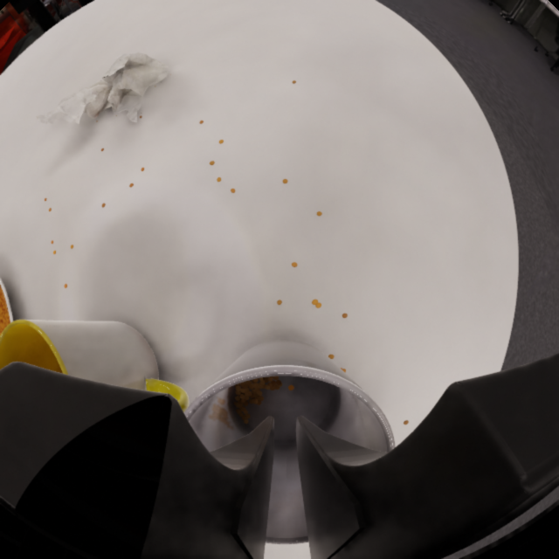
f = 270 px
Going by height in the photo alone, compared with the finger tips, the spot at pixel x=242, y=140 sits higher.
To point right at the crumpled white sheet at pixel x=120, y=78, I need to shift 168 millimeters left and 228 millimeters up.
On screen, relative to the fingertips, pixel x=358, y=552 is lower.
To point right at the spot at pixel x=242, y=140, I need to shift 35 millimeters left and 137 millimeters up.
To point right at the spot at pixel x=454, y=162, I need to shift 167 millimeters right and 133 millimeters up.
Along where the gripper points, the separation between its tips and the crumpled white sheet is 175 millimeters.
